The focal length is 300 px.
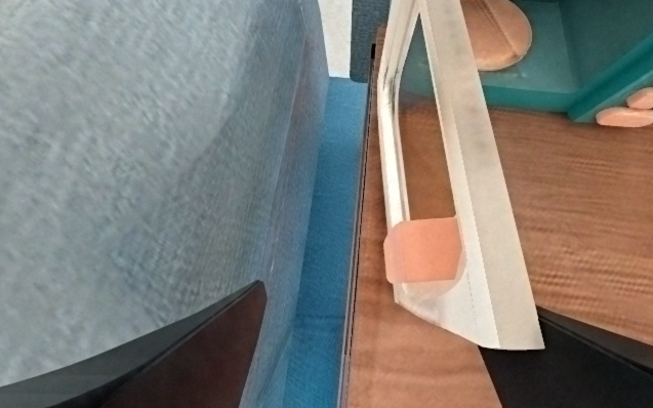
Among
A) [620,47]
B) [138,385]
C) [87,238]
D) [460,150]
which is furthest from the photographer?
[620,47]

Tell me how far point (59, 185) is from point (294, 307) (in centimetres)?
33.9

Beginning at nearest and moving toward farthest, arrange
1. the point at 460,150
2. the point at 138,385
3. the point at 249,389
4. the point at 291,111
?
the point at 138,385
the point at 460,150
the point at 249,389
the point at 291,111

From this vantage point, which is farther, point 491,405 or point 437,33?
point 491,405

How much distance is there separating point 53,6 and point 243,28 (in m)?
0.100

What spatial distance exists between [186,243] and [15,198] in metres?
0.072

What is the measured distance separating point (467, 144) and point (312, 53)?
1.139ft

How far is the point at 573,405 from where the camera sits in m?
0.064

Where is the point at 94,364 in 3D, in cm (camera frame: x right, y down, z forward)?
(-3.7, 2.5, 5.6)

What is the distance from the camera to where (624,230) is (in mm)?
219

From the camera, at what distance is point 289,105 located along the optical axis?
1.005ft

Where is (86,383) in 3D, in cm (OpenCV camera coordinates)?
(-3.3, 2.4, 4.8)

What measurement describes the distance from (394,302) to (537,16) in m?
0.266

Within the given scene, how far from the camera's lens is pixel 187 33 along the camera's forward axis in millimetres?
187

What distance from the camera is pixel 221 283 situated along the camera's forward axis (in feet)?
0.696

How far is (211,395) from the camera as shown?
0.261 ft

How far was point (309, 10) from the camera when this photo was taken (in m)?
0.340

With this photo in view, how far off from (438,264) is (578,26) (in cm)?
25.5

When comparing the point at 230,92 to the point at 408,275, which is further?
the point at 230,92

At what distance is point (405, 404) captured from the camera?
0.205 meters

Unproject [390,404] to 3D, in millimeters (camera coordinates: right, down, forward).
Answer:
(42, 123, 206)

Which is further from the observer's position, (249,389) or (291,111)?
(291,111)

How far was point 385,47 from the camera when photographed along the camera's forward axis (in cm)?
18.2
